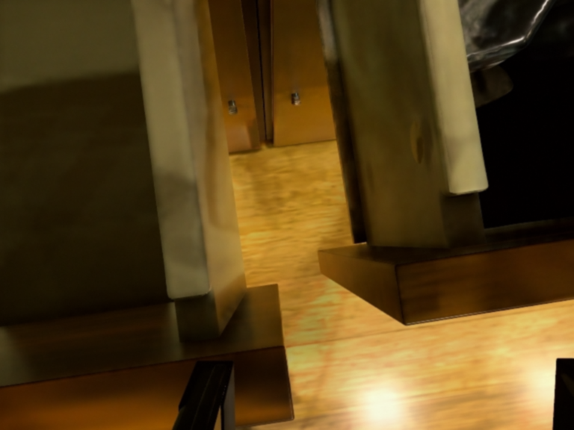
> Which lies at a shorter distance from the camera: the point at <433, 136> or the point at <404, 240>?
point at <433, 136>
> what depth is the point at <345, 213> at
I need it in meters. Roughly is fine. Number only.
1.10
> How much further from the camera does the point at <528, 51> appear to be than the point at <156, 154>? I need it in meters. Roughly is fine. Number only.
0.08
